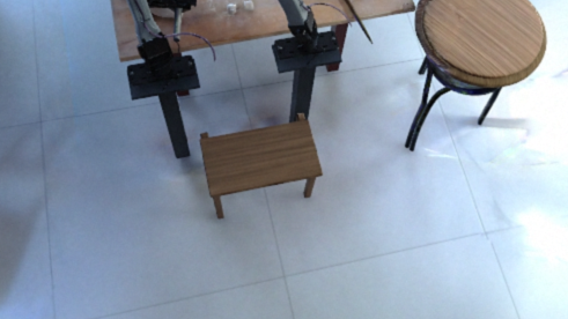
Q: what is distance of the black metal stool located at 412,133 to the camera
Answer in feet. Number only.
A: 7.9
Q: What's the z-distance of pixel 302,7 from the camera (feet)? Number only.
A: 6.0
Q: How far back from the lens is the round brown disc located at 419,17 (feet)? Number only.
A: 6.7
Q: Of pixel 135,2 and pixel 133,43, is the latter farther from the camera? (Y/N)
A: Y
Q: For this image, determine the depth of pixel 324,58. Answer in feet. Number only.
A: 6.6
Q: Report the depth value at the low wooden stool located at 258,157. Answer in feet. Number only.
A: 7.0
Q: Check: pixel 454,8 nearer than 3.6 ft to camera? (Y/N)
A: N
